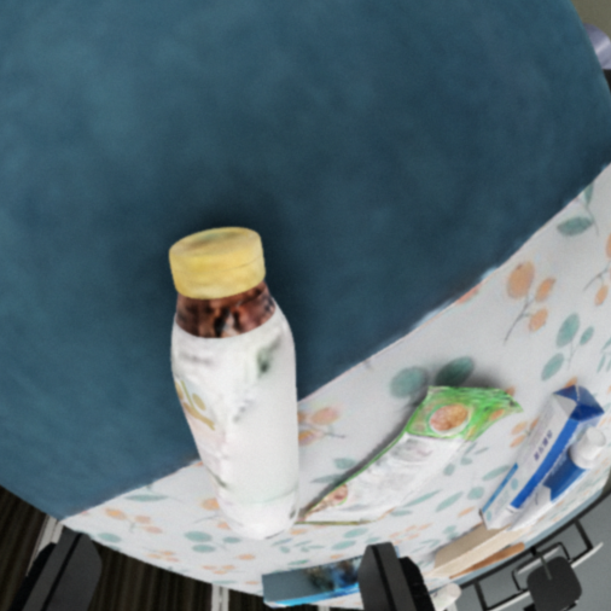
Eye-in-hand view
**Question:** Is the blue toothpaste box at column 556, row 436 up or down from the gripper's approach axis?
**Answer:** down

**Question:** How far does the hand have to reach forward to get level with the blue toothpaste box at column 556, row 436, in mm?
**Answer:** 122mm

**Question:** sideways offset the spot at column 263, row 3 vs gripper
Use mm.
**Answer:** right 13mm

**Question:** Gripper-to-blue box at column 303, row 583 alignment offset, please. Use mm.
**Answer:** right 75mm / down 380mm

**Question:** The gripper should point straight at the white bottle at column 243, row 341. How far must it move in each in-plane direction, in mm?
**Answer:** right 4mm / up 48mm

